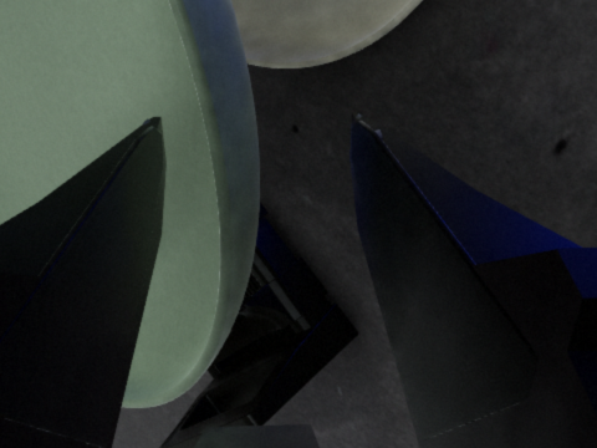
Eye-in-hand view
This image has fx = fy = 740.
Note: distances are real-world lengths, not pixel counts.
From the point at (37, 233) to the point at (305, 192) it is 26.4cm.
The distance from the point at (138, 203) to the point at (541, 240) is 5.9cm.
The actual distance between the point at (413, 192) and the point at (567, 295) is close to 3.8cm.
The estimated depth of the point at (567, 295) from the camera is 6.3cm.
